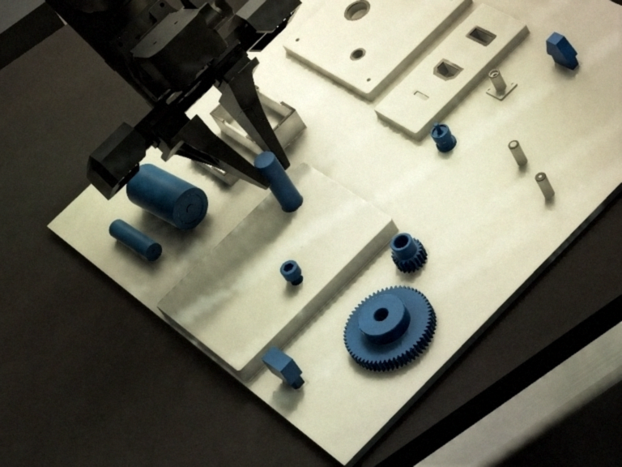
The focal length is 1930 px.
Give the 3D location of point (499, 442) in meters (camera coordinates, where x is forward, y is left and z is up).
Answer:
(1.901, -0.186, -0.206)

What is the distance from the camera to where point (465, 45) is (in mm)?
1406

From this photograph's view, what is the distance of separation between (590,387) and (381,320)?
67.3 cm

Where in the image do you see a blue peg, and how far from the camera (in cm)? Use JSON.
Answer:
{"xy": [279, 183], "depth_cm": 134.5}

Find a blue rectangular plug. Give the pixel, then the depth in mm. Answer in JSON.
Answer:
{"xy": [283, 370], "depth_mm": 1258}

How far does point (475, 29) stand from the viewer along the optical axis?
55.62 inches

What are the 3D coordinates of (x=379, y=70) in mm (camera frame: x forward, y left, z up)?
(1428, -51, 120)

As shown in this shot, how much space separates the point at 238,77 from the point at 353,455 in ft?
0.910

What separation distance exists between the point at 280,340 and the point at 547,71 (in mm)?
272

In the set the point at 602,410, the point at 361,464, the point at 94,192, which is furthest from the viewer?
the point at 602,410

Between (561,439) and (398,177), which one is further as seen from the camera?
(561,439)

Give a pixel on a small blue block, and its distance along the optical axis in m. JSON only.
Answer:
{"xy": [557, 52], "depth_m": 1.348}

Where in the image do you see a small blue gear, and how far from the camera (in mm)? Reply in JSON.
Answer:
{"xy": [402, 244], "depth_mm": 1302}

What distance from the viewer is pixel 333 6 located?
1498mm

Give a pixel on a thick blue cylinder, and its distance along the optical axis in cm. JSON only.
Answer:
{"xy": [176, 193], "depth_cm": 140.1}

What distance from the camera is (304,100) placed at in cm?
145.6

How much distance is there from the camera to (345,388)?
49.63 inches

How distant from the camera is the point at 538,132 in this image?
133.3 centimetres

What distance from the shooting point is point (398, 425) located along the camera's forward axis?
123.3cm

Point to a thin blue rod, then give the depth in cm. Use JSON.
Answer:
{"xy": [136, 240], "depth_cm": 141.5}

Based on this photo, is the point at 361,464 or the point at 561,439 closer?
the point at 361,464

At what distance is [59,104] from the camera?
1.591 m

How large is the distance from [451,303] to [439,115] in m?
0.169
